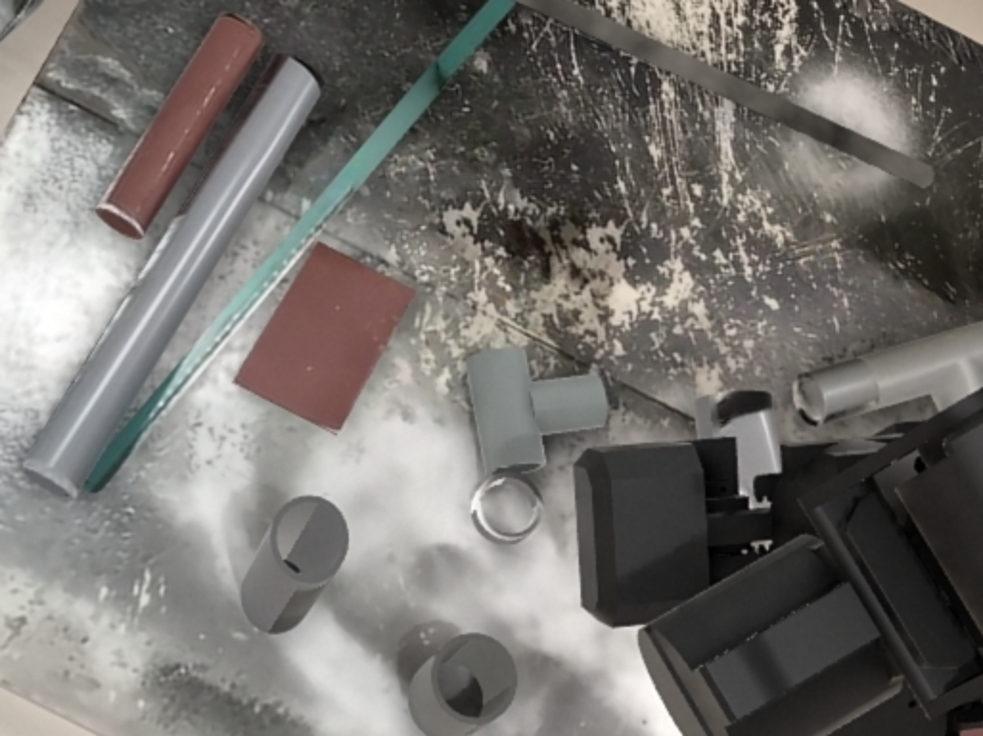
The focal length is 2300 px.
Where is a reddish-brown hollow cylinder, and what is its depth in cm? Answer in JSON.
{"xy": [129, 190], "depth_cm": 92.7}
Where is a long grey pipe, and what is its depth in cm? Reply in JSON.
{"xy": [68, 424], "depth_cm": 89.8}
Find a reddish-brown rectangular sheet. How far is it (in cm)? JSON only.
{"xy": [340, 321], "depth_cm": 94.8}
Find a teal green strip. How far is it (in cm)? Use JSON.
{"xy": [205, 351], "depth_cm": 93.7}
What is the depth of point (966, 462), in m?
0.636
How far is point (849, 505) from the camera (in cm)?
68.6
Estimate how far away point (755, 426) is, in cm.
93.3
